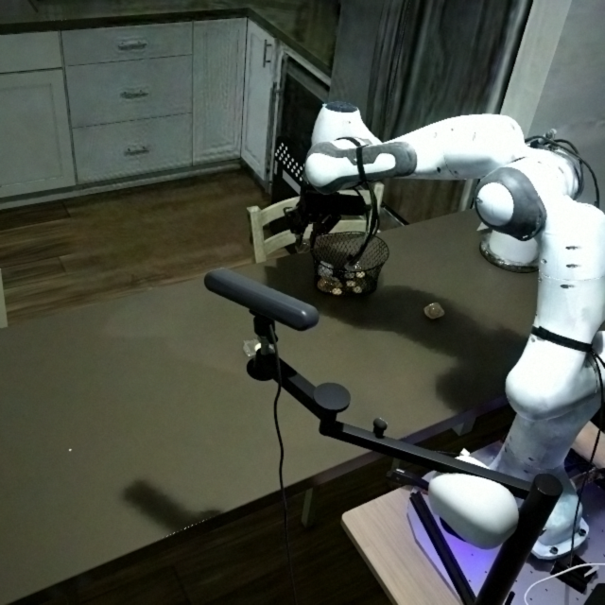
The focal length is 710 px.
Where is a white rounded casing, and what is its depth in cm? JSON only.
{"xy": [483, 527], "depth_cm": 84.7}
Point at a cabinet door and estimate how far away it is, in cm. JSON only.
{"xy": [263, 61], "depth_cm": 332.1}
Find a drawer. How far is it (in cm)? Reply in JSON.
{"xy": [131, 43], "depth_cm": 320.2}
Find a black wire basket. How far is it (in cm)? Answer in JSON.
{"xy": [372, 287], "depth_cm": 177.4}
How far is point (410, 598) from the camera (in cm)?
129.3
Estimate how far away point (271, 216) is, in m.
2.03
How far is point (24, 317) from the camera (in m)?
2.93
